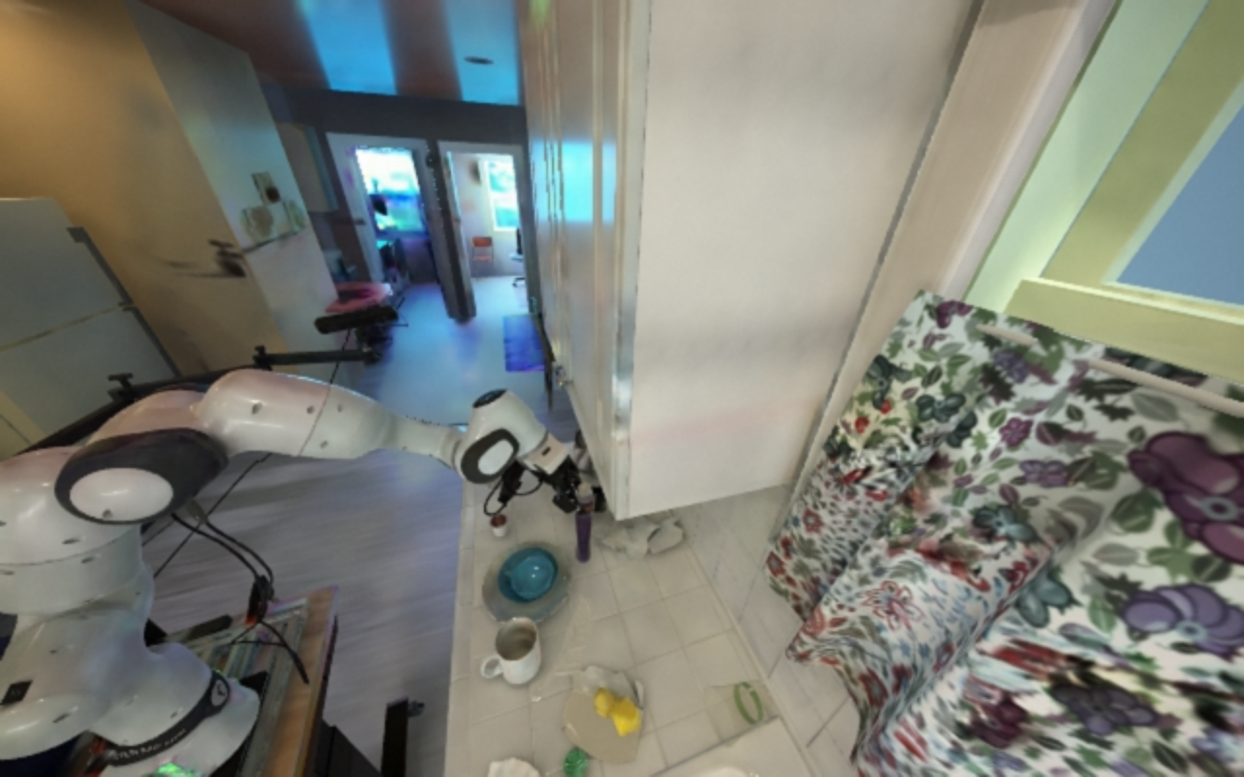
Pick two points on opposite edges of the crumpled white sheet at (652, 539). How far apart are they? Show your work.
Real size ≈ 21.8 cm
Endpoints: (606, 539), (682, 539)
Size in pixels = 682 − 606 = 76 px
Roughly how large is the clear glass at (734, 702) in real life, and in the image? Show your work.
Real size ≈ 12.5 cm
Endpoints: (710, 724), (760, 681)
Size in pixels = √((760 − 710)² + (724 − 681)²) = 66 px
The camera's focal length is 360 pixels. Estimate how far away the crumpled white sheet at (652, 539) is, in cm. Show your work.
Depth = focal length × real size ÷ size in pixels = 360 × 21.8 ÷ 76 = 103.3 cm
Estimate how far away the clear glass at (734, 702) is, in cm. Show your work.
Depth = focal length × real size ÷ size in pixels = 360 × 12.5 ÷ 66 = 68.2 cm
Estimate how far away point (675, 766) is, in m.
0.650
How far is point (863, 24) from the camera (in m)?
0.302
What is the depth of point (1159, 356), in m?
0.304
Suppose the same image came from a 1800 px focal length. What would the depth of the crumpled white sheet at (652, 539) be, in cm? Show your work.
Depth = focal length × real size ÷ size in pixels = 1800 × 21.8 ÷ 76 = 516.3 cm
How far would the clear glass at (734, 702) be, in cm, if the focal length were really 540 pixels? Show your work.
Depth = focal length × real size ÷ size in pixels = 540 × 12.5 ÷ 66 = 102.3 cm
